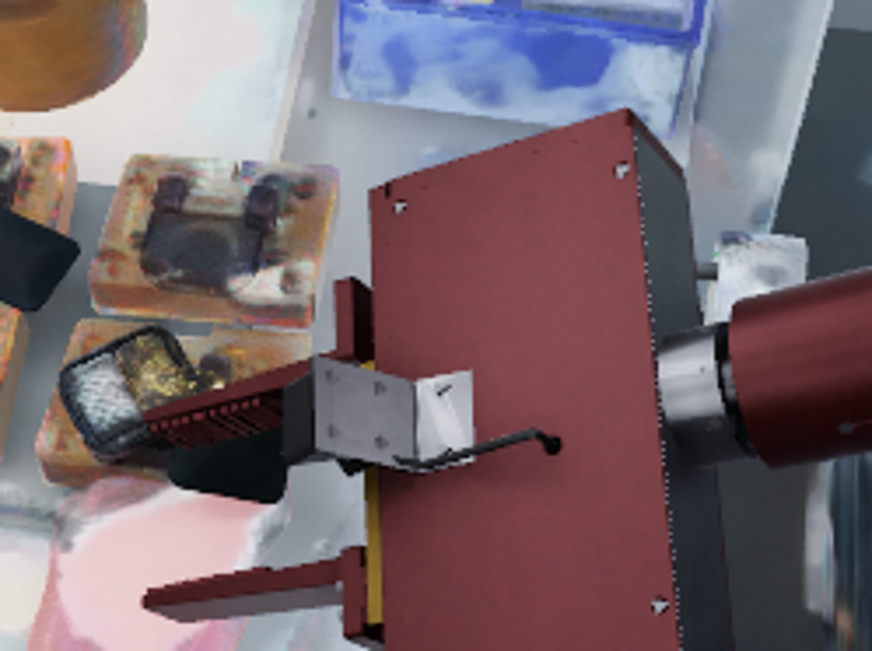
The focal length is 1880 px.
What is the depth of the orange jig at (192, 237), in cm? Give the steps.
True size: about 8.8 cm
Opposite edges: (101, 231), (332, 248)
Apparent size = sqrt((332 - 101)^2 + (248 - 231)^2) = 232 px
Depth = focal length * true size / apparent size = 1880 * 8.8 / 232 = 71.3 cm
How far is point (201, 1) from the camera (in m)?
0.827
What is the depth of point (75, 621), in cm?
63.5
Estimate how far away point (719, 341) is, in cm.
49.0
